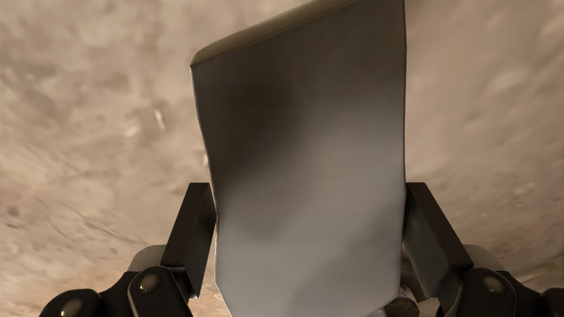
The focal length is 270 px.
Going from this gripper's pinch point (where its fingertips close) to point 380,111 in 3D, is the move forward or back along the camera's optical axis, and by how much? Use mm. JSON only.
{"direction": "back", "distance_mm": 53}

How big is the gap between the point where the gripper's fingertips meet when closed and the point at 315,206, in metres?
0.030

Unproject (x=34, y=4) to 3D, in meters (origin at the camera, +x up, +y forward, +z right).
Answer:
(0.101, 0.176, -0.162)

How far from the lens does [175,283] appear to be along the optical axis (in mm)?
76

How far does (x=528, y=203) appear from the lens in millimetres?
298

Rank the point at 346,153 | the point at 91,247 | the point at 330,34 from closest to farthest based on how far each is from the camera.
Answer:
the point at 330,34 < the point at 346,153 < the point at 91,247

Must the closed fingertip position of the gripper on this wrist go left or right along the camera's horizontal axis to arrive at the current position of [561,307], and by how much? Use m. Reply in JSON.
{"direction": "right", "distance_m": 0.062}

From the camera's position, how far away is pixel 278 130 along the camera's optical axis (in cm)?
7.8

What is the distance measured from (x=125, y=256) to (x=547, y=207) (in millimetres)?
516

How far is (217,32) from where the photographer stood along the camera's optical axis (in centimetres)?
18.7

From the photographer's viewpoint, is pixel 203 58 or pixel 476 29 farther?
pixel 476 29

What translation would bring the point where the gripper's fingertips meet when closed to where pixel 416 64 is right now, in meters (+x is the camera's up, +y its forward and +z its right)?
(0.082, 0.074, 0.090)

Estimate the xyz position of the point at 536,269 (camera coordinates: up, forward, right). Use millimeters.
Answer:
(-159, 385, 365)

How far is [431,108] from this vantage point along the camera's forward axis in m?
0.225

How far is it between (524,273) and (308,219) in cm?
47.0

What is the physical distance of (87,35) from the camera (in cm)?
18.8

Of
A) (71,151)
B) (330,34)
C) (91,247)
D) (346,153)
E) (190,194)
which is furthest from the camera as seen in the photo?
(91,247)

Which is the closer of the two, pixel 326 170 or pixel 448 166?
pixel 326 170

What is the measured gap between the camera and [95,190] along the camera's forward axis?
0.924 ft

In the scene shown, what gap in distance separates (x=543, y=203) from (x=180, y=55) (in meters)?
0.399

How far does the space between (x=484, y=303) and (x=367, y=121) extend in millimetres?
57

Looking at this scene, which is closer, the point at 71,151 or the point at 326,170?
the point at 326,170

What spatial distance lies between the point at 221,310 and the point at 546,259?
492mm

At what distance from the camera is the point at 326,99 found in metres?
0.073

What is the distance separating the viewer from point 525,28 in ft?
0.613

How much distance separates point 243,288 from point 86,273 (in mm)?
373

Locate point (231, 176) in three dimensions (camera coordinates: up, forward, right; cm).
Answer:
(-0.6, 9.0, -1.7)
